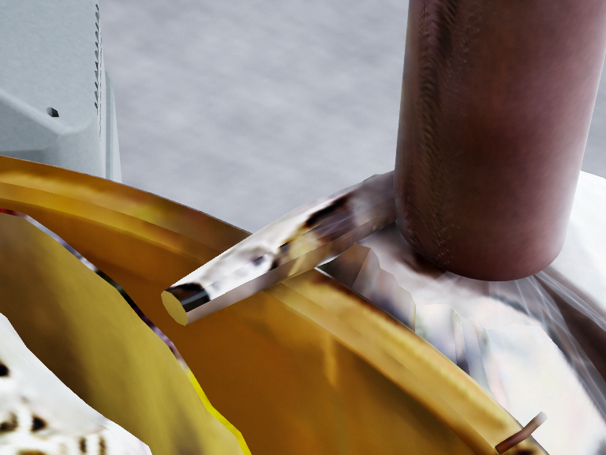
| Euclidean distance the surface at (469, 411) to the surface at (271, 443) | 9.0 centimetres |
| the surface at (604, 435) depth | 43.0 centimetres |
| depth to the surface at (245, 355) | 45.1 centimetres |
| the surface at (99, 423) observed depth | 39.0 centimetres |
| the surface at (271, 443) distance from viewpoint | 47.4 centimetres |
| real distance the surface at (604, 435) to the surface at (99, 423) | 13.3 centimetres |
